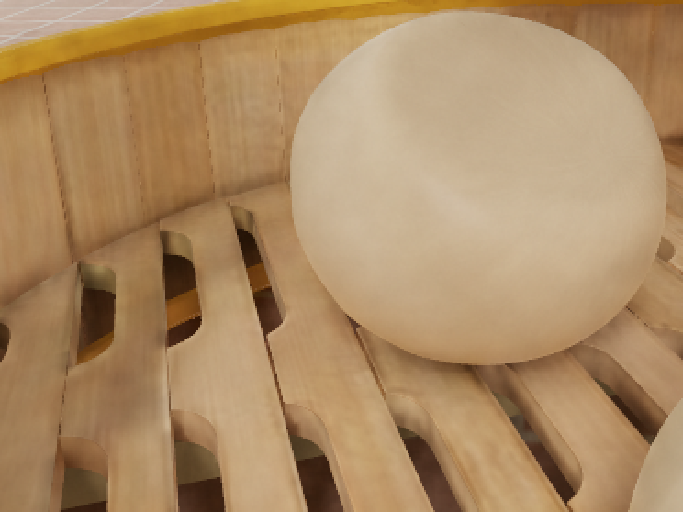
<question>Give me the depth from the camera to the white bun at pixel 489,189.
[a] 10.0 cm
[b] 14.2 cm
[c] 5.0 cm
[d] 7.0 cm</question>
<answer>a</answer>
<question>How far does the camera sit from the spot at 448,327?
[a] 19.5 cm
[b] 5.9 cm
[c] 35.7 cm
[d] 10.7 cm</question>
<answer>d</answer>
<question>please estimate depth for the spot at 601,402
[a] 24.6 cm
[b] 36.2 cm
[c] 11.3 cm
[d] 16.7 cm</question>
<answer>c</answer>
